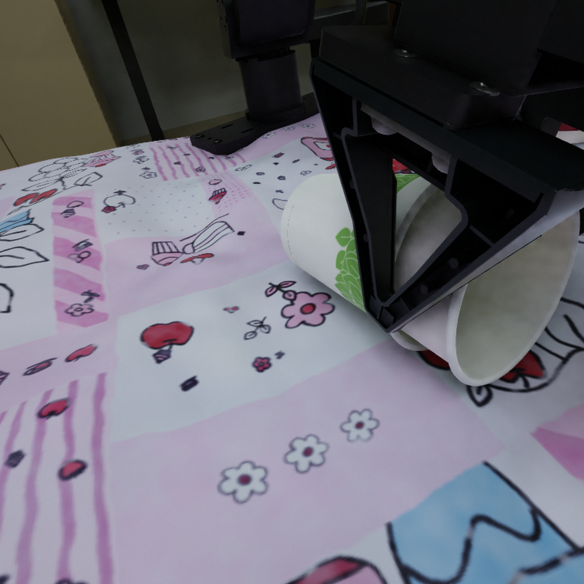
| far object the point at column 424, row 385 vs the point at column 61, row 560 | the point at column 424, row 385 |
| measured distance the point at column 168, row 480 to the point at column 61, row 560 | 3.3 centimetres |
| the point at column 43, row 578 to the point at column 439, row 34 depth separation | 3.1 centimetres |
